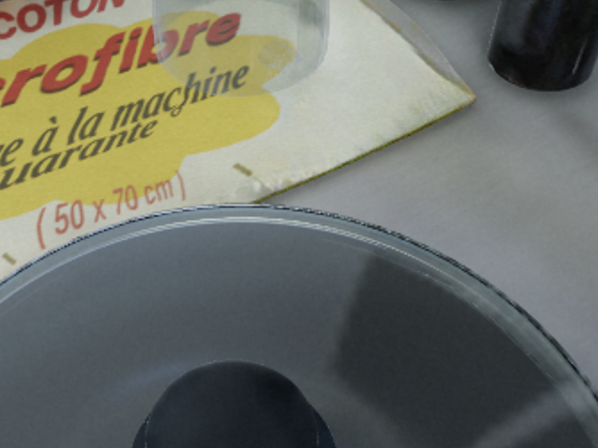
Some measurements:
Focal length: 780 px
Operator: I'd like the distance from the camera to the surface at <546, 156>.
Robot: About 523 mm
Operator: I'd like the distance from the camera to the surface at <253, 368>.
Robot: About 216 mm
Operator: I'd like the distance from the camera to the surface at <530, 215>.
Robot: About 487 mm
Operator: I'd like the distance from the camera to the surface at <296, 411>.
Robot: About 207 mm
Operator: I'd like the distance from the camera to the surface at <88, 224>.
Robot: About 461 mm
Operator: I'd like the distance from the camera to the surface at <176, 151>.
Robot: About 507 mm
